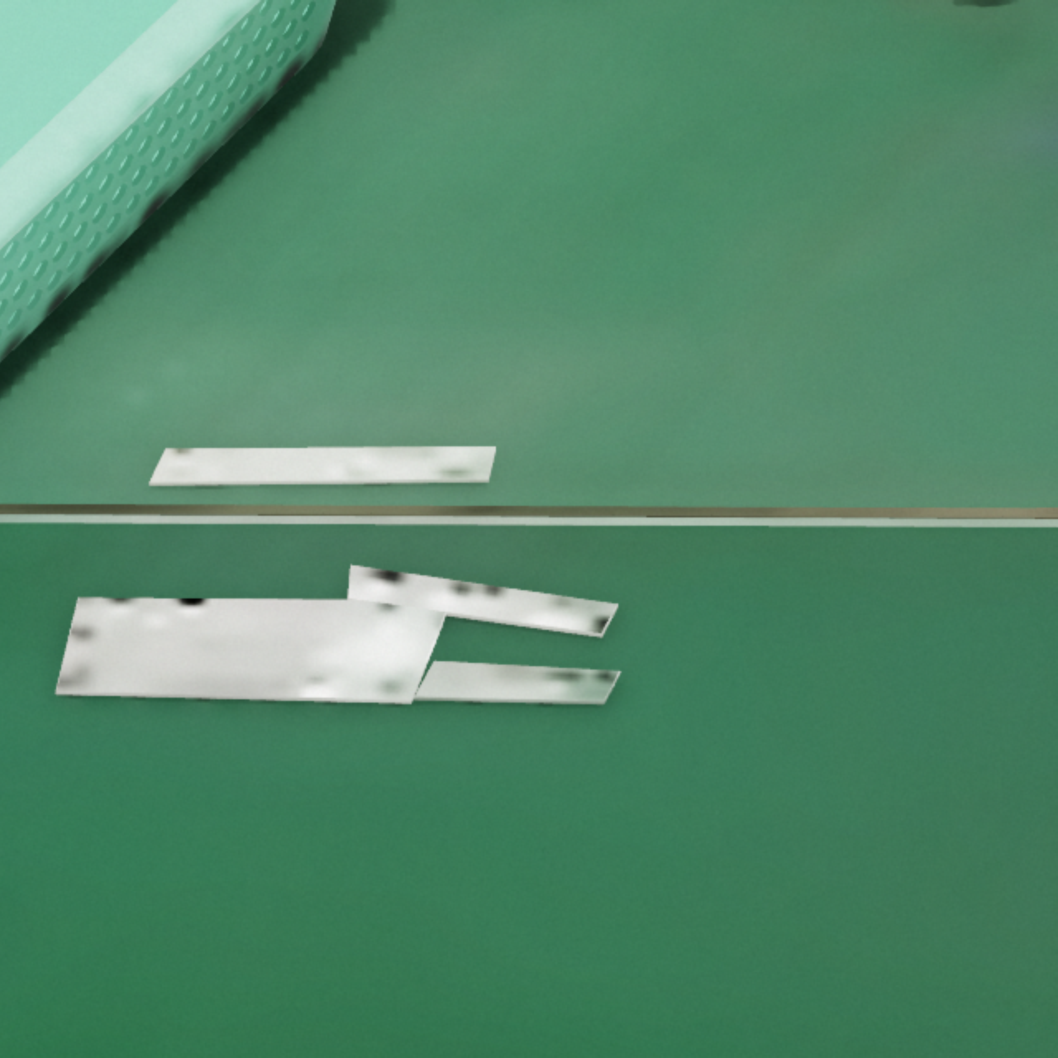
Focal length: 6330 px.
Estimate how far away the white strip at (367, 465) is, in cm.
181.4
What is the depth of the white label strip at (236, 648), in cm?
176.1
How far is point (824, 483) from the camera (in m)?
1.815
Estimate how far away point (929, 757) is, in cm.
173.4
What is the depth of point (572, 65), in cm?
195.5
